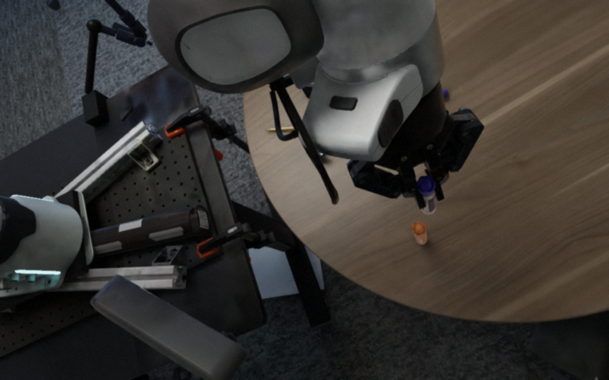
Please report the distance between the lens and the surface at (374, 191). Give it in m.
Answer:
approx. 0.398 m
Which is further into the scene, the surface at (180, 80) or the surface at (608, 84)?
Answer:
the surface at (180, 80)
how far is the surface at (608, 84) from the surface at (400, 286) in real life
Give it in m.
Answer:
approx. 0.462 m
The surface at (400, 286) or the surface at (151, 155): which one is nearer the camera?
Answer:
the surface at (400, 286)
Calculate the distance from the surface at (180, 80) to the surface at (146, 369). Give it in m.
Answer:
approx. 0.584 m
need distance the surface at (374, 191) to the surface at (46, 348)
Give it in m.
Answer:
approx. 0.775 m
